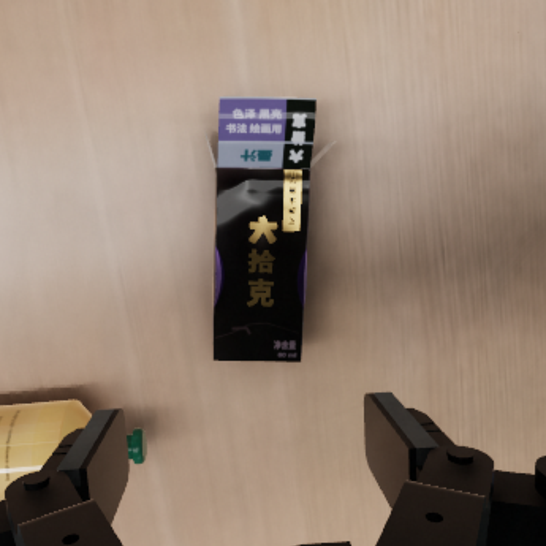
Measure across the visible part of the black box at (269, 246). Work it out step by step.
True span ≈ 14.1 cm
Endpoints: (269, 96), (269, 360)
Span in pixels = 360 - 96 = 264 px
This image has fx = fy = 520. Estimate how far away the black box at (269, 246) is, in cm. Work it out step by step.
Distance from the camera = focal length * true span / span in pixels = 520 * 14.1 / 264 = 27.8 cm
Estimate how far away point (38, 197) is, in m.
0.309
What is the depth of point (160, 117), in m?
0.301
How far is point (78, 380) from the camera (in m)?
0.331
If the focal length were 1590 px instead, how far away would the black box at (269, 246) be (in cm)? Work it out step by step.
Distance from the camera = focal length * true span / span in pixels = 1590 * 14.1 / 264 = 84.9 cm
